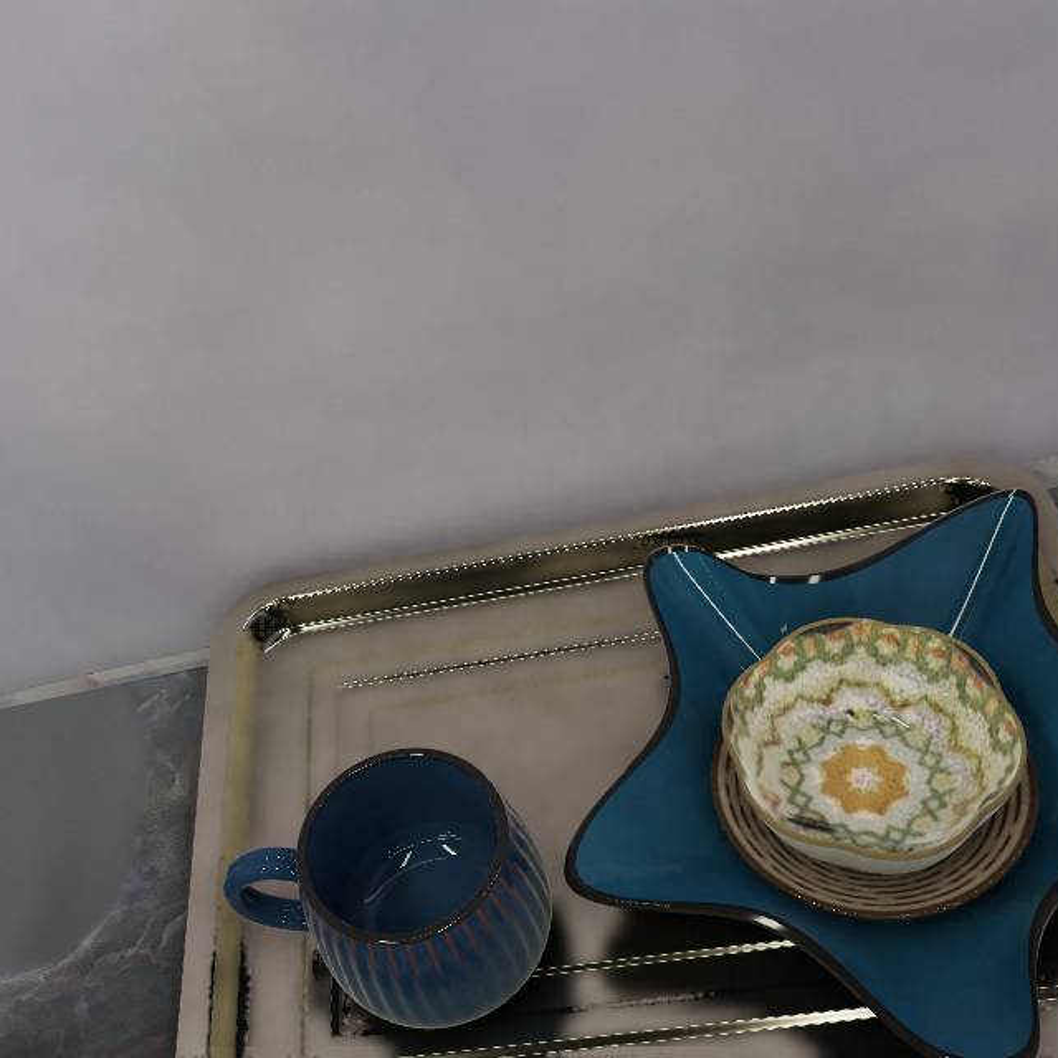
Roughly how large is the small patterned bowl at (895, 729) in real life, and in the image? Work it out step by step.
Actual size ≈ 9.1 cm
Edge pixels: (785, 636), (962, 844)
Size in pixels = sqrt((962 - 785)^2 + (844 - 636)^2) = 273 px
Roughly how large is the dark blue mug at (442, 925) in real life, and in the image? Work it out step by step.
Actual size ≈ 9.1 cm
Edge pixels: (315, 799), (512, 995)
Size in pixels = sqrt((512 - 315)^2 + (995 - 799)^2) = 278 px
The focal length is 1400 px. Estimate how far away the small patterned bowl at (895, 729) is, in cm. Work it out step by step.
Distance = focal length * actual size / size in pixels = 1400 * 9.1 / 273 = 46.7 cm
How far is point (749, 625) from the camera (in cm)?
53.0
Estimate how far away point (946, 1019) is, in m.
0.41
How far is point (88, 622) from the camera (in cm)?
64.4
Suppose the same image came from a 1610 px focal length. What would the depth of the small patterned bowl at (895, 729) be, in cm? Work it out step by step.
Distance = focal length * actual size / size in pixels = 1610 * 9.1 / 273 = 53.7 cm
